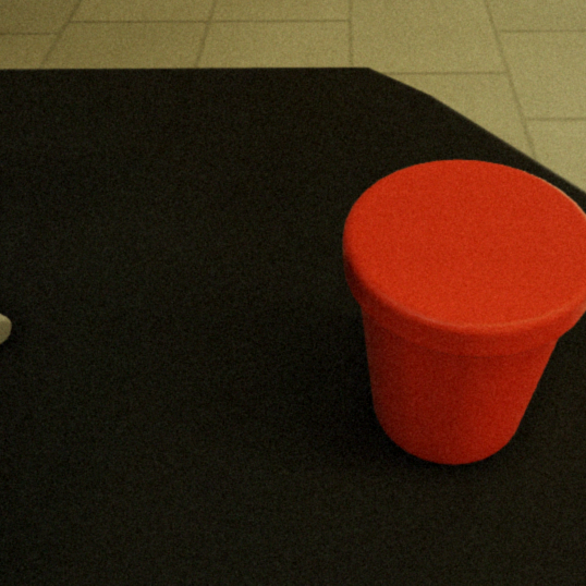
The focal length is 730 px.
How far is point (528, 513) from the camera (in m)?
0.186
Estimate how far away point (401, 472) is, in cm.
19.4
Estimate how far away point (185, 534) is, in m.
0.182
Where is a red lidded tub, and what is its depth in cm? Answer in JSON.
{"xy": [449, 268], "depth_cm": 15.6}
